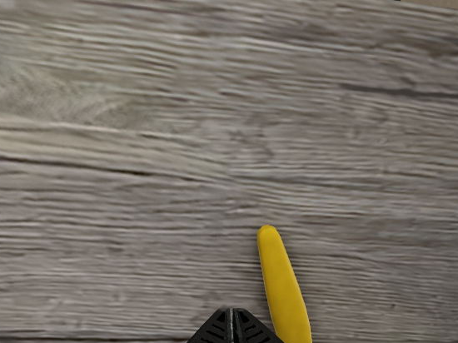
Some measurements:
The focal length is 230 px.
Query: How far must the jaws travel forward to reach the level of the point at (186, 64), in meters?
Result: Roughly 0.038 m
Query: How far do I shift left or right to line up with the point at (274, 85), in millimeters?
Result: Right 22 mm
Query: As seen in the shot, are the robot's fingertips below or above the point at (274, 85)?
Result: Below
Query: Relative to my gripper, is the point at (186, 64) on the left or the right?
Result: Left
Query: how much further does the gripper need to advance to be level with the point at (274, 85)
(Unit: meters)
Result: Roughly 0.040 m
